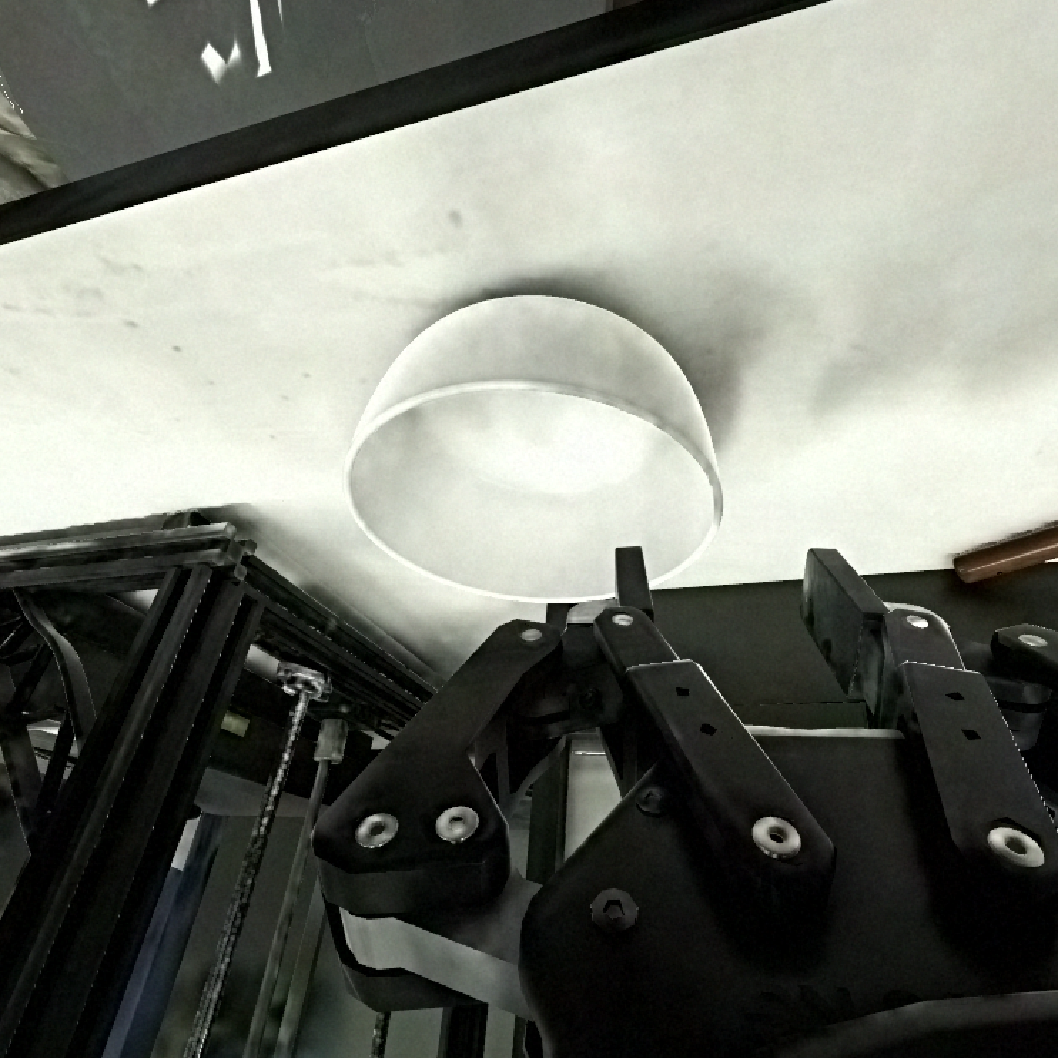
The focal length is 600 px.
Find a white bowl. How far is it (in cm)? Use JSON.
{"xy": [484, 461], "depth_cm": 23.9}
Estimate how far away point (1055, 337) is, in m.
0.183
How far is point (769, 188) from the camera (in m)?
0.151
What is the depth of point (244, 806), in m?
0.555
